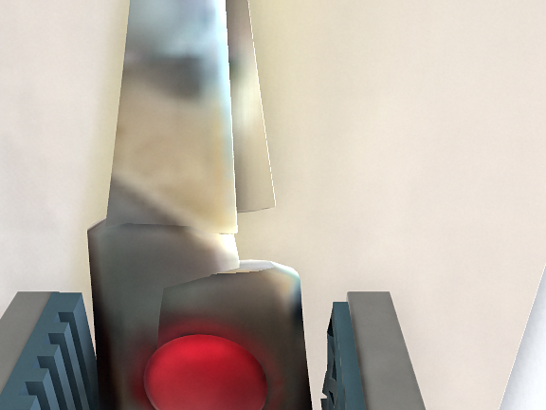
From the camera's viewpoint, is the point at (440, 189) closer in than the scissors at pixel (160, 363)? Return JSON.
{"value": false}
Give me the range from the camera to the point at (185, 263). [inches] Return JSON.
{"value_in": 3.2}
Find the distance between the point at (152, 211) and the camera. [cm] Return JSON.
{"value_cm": 8.1}
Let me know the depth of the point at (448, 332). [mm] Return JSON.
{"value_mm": 143}
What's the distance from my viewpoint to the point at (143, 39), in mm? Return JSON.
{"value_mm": 77}
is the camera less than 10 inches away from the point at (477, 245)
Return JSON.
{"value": true}
